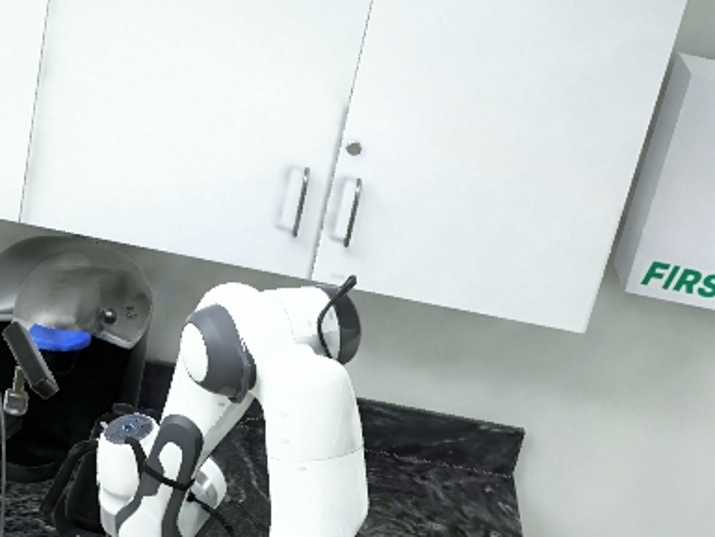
camera-to-spot at pixel [281, 177] distance	8.2 ft
distance the spot at pixel [491, 428] to the spot at pixel [281, 177]	2.5 ft
camera-to-spot at pixel [714, 287] distance	9.1 ft
measured depth of the spot at pixel [389, 372]	9.8 ft
camera proximity the spot at pixel [491, 428] vs the spot at pixel [461, 49]	the spot at pixel [461, 49]
the spot at pixel [210, 130] range from camera	8.1 ft
